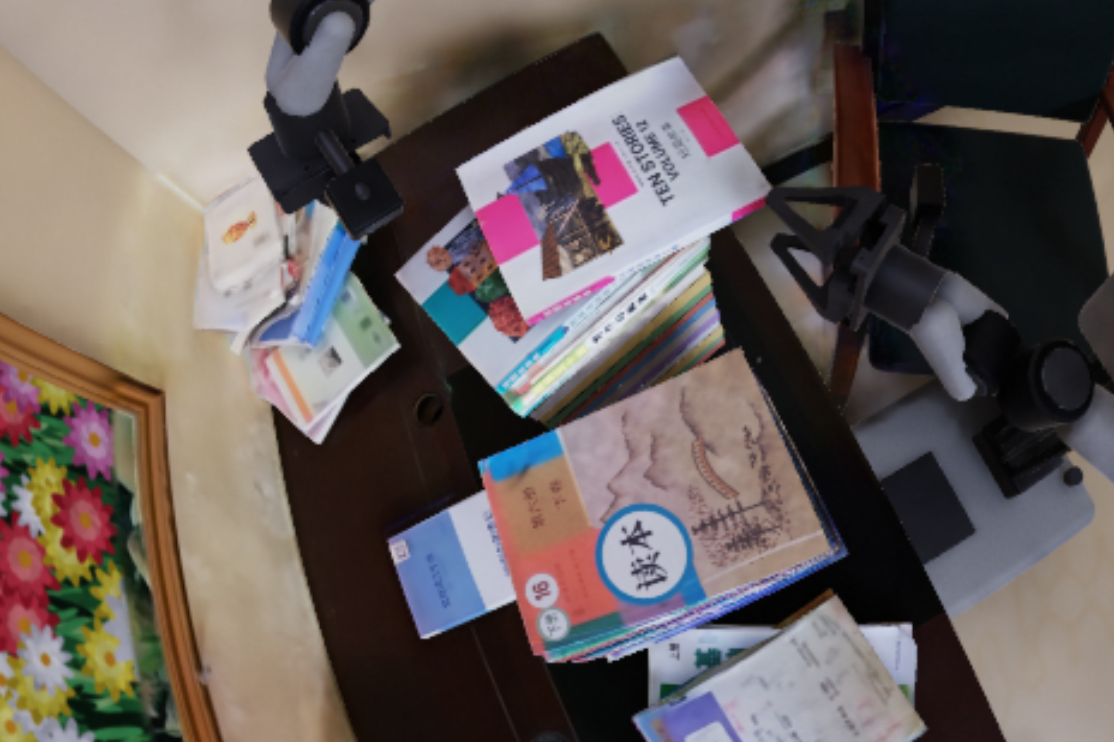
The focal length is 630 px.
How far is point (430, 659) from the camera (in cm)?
73.2
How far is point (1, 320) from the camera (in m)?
0.434
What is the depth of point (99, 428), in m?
0.560
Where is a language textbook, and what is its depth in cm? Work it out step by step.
Pixel: (668, 479)
Edge pixels: (600, 410), (684, 607)
Apparent span = sqrt((684 - 600)^2 + (607 - 410)^2) = 214 px
Real span ≈ 18.1 cm
Depth = focal length * real span / apparent span = 630 * 18.1 / 214 = 53.3 cm
